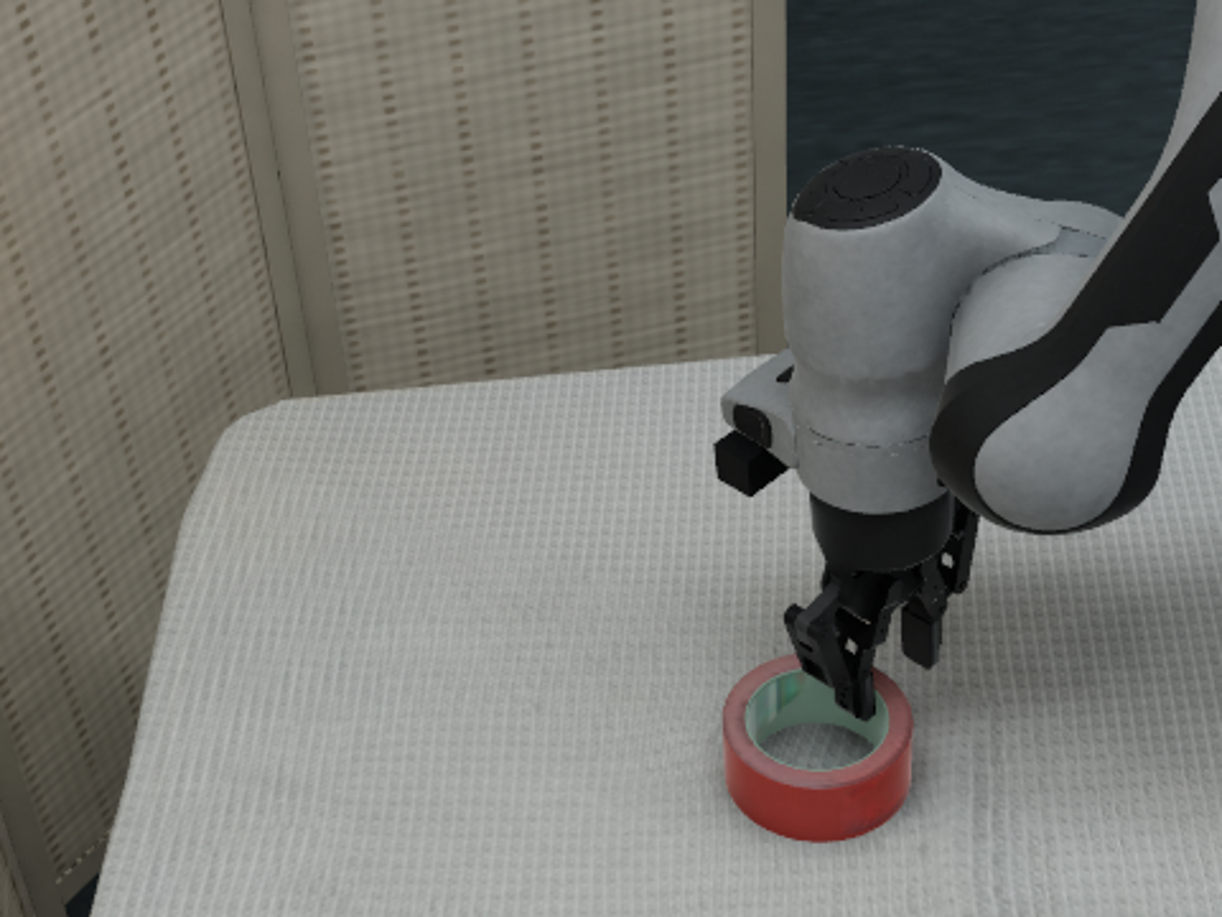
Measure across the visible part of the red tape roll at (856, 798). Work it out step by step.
Physical size ≈ 10.3 cm
Edges: (723, 745), (911, 753)
Size in pixels = √((911 - 723)² + (753 - 745)²) = 188 px
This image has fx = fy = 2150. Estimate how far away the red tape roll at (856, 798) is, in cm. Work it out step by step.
Distance from the camera = focal length × physical size / size in pixels = 2150 × 10.3 / 188 = 117.8 cm
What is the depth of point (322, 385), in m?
2.19
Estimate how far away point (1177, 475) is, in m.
1.40
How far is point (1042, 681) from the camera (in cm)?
127.1
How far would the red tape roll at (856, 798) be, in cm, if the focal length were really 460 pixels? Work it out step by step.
Distance from the camera = focal length × physical size / size in pixels = 460 × 10.3 / 188 = 25.2 cm
